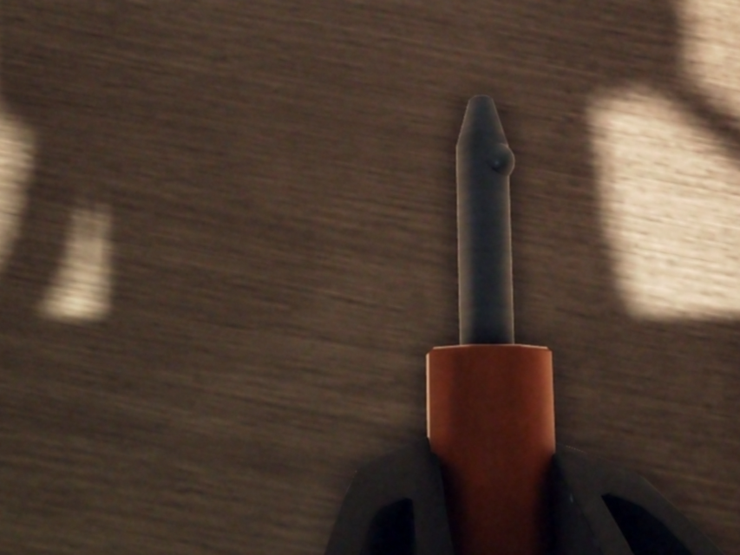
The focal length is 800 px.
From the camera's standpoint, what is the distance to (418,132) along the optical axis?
0.102 meters

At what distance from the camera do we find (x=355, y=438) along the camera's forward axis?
9.7 centimetres

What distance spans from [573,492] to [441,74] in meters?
0.059

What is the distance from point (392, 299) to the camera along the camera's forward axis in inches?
3.90

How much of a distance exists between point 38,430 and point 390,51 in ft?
0.211

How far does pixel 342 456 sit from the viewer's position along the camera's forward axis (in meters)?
0.096

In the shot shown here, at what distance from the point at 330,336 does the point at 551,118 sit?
0.040 meters

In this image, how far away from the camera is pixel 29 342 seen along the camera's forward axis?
0.321ft

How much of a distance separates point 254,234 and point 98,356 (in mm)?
24

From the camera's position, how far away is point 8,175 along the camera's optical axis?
101mm

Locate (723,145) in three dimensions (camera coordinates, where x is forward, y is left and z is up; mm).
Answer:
(103, -46, 17)

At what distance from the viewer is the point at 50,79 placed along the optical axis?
0.337 ft

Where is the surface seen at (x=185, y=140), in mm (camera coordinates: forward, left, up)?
(102, 23, 17)

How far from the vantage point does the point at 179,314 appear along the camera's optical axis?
9.9cm
